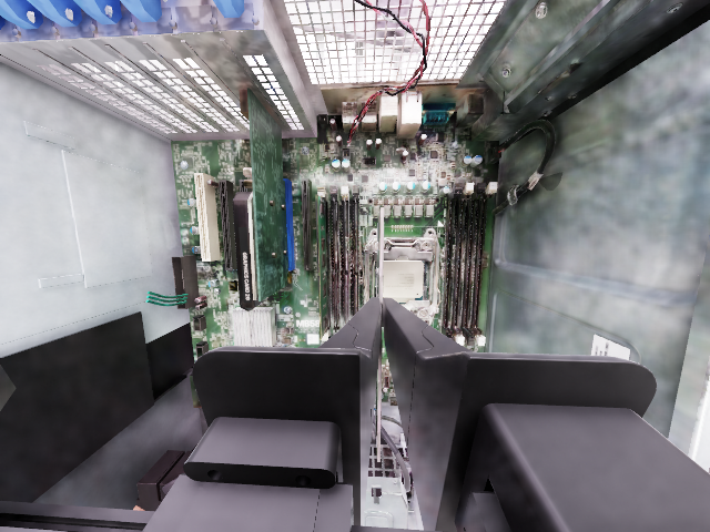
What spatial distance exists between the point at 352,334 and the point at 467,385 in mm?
37

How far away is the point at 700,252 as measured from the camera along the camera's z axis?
8.7 cm

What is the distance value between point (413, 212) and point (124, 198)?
257 millimetres

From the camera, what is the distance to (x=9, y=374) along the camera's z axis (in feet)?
0.395

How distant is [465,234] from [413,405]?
198 millimetres

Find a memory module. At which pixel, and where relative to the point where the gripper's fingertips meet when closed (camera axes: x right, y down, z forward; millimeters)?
[323, 314], offset (-44, 27, 104)

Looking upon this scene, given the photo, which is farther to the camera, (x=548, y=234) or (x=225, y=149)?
(x=225, y=149)

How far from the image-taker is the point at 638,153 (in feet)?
0.353

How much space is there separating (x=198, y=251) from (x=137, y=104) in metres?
0.122

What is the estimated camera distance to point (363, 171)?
0.706 feet

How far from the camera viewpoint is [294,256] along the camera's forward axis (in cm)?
22.9

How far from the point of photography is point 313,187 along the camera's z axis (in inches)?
8.63

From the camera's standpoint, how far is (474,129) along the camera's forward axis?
0.202m

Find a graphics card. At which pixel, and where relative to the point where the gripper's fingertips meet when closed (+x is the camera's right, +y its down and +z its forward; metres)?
(267, 183), offset (-0.082, -0.086, 0.063)

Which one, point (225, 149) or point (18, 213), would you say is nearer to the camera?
point (18, 213)

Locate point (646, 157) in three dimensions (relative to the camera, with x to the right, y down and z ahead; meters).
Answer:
(0.141, -0.052, 0.105)

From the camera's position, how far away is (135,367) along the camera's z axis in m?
0.187

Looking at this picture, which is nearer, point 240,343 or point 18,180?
point 18,180

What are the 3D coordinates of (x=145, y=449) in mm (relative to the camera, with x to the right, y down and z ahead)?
(-199, 175, 206)
